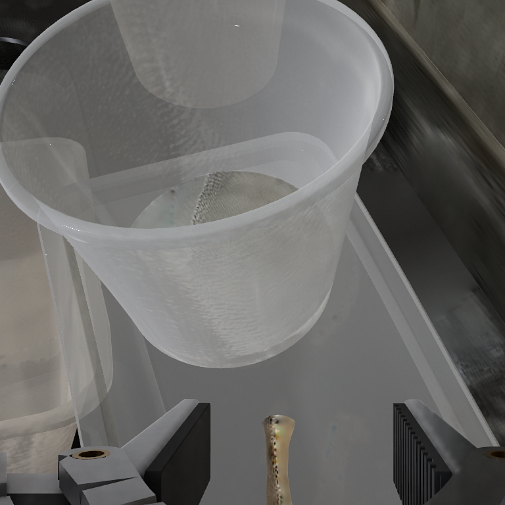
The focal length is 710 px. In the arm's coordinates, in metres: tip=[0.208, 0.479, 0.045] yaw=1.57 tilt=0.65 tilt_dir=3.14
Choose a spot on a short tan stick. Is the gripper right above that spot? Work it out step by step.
Short tan stick: at (275, 491)
Spot straight below the gripper: (301, 495)
Offset right in the picture ≈ -0.008 m
Offset up in the picture ≈ -0.003 m
Picture right, in the arm's axes = (cos(yaw), sin(yaw)) = (cos(1.57), sin(1.57)) = (0.001, 1.000)
Picture up, in the arm's axes = (-sin(yaw), cos(yaw)) = (-1.000, 0.001)
Move = offset right * picture right + offset up * picture up = -0.008 * (0.001, 1.000) + (-0.003) * (-1.000, 0.001) = (0.003, -0.008) m
New position = tip + move = (0.208, 0.479) + (0.003, -0.008) = (0.211, 0.471) m
Distance to move = sqrt(0.003^2 + (-0.008)^2) = 0.009 m
Lined up (within 0.02 m)? 0.009 < 0.02, so yes
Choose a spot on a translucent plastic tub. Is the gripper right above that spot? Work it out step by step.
Translucent plastic tub: at (257, 183)
Spot straight below the gripper: (301, 495)
Offset right in the picture ≈ -0.019 m
Offset up in the picture ≈ 0.116 m
Picture right, in the arm's axes = (cos(yaw), sin(yaw)) = (cos(1.57), sin(1.57)) = (0.001, 1.000)
Picture up, in the arm's axes = (-sin(yaw), cos(yaw)) = (-1.000, 0.001)
Move = offset right * picture right + offset up * picture up = -0.019 * (0.001, 1.000) + 0.116 * (-1.000, 0.001) = (-0.116, -0.019) m
New position = tip + move = (0.208, 0.479) + (-0.116, -0.019) = (0.092, 0.460) m
Distance to move = sqrt((-0.116)^2 + (-0.019)^2) = 0.118 m
Lined up (within 0.02 m)? 0.118 >= 0.02, so no
